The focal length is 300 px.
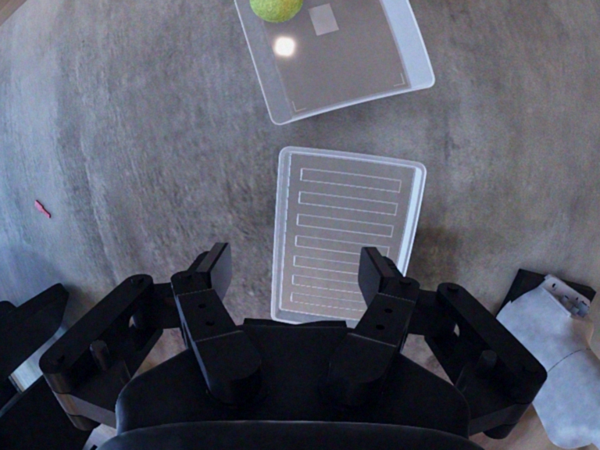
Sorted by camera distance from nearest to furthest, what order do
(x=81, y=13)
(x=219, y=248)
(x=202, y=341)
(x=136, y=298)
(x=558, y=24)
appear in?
(x=202, y=341) → (x=136, y=298) → (x=219, y=248) → (x=558, y=24) → (x=81, y=13)

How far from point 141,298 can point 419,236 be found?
36.2 centimetres

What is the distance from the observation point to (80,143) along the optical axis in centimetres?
41.5

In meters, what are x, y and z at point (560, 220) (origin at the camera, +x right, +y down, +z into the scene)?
(0.402, -0.007, 0.336)

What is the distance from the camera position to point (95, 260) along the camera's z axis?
1.608ft

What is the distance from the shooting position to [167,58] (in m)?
0.35

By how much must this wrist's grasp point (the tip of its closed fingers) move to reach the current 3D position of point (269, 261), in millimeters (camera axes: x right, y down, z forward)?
(-41, 33, 274)

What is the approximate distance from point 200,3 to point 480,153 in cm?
43.1

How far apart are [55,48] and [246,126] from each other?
17.67 inches

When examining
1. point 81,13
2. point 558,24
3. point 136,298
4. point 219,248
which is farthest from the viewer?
point 81,13

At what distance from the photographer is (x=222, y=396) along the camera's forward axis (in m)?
0.05

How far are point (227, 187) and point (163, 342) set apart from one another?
14.22 inches

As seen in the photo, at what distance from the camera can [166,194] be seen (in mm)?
418

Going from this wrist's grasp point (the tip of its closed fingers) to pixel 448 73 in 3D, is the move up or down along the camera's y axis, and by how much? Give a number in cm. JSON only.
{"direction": "up", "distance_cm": 20.9}

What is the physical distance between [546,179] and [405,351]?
0.35m

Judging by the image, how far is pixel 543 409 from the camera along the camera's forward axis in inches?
8.96

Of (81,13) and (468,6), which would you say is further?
(81,13)

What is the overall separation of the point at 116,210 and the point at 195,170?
0.18 metres

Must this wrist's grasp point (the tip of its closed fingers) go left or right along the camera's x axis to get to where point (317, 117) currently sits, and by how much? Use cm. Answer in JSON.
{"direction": "right", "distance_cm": 2.4}

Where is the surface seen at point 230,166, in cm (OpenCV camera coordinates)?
(-9.4, -8.0, 39.0)

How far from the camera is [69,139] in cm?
41.6

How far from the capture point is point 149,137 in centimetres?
39.3

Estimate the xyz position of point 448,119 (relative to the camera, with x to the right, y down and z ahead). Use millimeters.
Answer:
(186, -132, 328)

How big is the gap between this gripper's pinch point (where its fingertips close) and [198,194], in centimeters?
30.2

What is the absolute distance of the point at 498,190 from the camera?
0.34 metres

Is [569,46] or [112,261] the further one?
[112,261]

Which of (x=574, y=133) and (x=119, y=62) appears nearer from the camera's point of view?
(x=574, y=133)
